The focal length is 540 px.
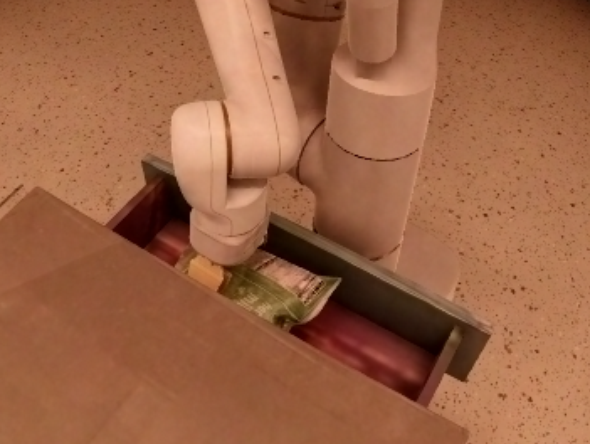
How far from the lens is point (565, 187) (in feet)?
6.272

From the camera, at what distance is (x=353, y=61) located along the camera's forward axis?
0.638 m

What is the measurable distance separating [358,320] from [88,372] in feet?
1.419

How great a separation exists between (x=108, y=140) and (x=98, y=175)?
0.189 metres

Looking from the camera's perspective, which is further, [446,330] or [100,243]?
[446,330]

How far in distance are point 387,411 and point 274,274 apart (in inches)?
10.09

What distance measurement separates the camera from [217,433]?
1.562 ft

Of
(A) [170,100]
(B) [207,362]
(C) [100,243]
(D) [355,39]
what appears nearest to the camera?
(B) [207,362]

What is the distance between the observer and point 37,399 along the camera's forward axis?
1.592ft

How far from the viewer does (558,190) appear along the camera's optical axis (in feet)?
6.226

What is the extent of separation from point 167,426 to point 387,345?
15.84 inches

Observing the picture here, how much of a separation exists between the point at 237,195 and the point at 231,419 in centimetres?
22.0

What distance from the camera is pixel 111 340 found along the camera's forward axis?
1.747 feet

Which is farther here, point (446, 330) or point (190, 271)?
point (446, 330)

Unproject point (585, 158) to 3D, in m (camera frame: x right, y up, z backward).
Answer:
(1.211, 0.281, -2.025)

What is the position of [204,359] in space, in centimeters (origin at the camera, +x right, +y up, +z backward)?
(-9.1, -13.7, -52.4)

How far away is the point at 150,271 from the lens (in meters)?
0.588

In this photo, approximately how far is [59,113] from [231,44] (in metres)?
1.859

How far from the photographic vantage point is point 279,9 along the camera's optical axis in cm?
70.7

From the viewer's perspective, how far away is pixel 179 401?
495 mm

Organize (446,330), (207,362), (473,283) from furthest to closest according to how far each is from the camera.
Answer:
1. (473,283)
2. (446,330)
3. (207,362)

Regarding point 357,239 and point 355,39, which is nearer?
point 355,39

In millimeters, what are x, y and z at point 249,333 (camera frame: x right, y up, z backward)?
(-47, -115, -544)
